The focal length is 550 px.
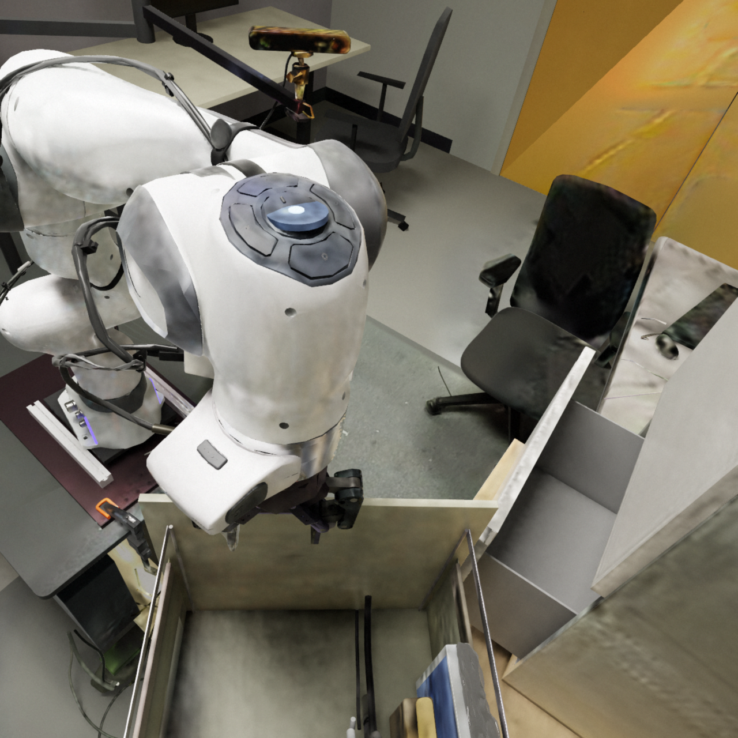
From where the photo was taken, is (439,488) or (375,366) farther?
(375,366)

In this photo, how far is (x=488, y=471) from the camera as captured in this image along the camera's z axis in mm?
2178

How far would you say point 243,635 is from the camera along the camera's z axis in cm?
71.2

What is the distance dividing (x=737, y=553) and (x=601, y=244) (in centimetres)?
165.1

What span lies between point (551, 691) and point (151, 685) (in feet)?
1.786

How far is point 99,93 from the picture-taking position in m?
0.436

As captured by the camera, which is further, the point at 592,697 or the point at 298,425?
the point at 592,697

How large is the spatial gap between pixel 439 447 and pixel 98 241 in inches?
65.71

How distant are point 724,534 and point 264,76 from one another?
40.75 inches

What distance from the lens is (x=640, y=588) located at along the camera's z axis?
0.545 metres

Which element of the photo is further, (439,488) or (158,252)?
(439,488)

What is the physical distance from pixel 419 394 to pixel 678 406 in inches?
68.33

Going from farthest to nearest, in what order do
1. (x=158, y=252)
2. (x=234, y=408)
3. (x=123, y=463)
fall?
(x=123, y=463) → (x=234, y=408) → (x=158, y=252)

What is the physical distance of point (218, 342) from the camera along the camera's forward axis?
286 millimetres

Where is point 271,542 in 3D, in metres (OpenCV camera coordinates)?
(-0.104, 0.185, 0.586)

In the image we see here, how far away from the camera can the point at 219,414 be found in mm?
336

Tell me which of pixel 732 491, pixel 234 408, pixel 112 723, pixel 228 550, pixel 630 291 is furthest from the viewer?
pixel 630 291

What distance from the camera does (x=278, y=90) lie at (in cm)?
102.8

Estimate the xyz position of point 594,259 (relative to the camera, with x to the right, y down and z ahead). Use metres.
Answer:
(0.802, -0.389, 1.958)

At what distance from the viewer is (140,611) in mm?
1494

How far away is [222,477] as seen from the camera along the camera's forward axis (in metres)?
0.327

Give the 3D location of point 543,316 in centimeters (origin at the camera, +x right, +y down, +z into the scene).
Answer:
(70.7, -21.4, 222.9)

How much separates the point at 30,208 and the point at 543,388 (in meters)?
1.625
